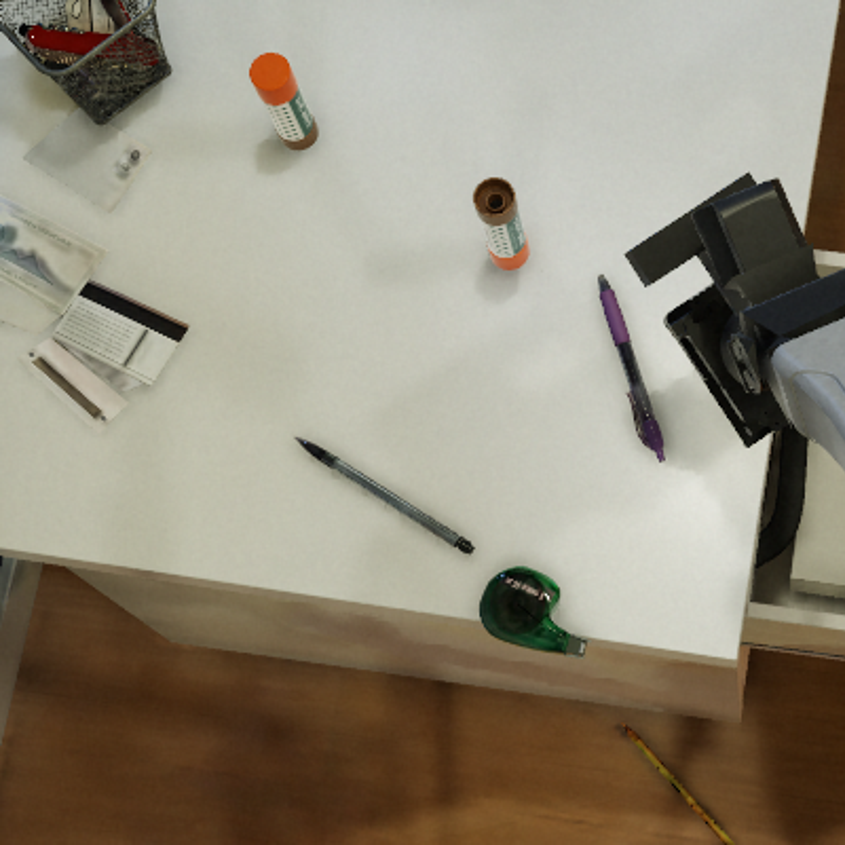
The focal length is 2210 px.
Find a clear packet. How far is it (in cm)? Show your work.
Location: (81, 170)
Endpoints: (67, 187), (107, 123)
Apparent size = √((107 - 67)² + (187 - 123)²) = 75 px
Actual size ≈ 5.6 cm
Distance = focal length · actual size / apparent size = 2210 · 5.6 / 75 = 165.0 cm
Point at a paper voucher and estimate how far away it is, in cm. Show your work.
Location: (47, 256)
Endpoints: (18, 289), (54, 222)
Apparent size = √((54 - 18)² + (289 - 222)²) = 76 px
Actual size ≈ 5.5 cm
Distance = focal length · actual size / apparent size = 2210 · 5.5 / 76 = 159.9 cm
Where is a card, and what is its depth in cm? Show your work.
Location: (140, 339)
Endpoints: (71, 305), (171, 356)
Apparent size = √((171 - 71)² + (356 - 305)²) = 112 px
Actual size ≈ 8.3 cm
Distance = focal length · actual size / apparent size = 2210 · 8.3 / 112 = 163.8 cm
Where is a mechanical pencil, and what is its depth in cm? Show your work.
Location: (417, 514)
Endpoints: (293, 437), (473, 551)
Apparent size = √((473 - 293)² + (551 - 437)²) = 213 px
Actual size ≈ 15.1 cm
Distance = focal length · actual size / apparent size = 2210 · 15.1 / 213 = 156.7 cm
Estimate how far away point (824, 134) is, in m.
2.386
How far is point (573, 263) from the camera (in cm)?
157.0
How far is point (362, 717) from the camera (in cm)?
222.3
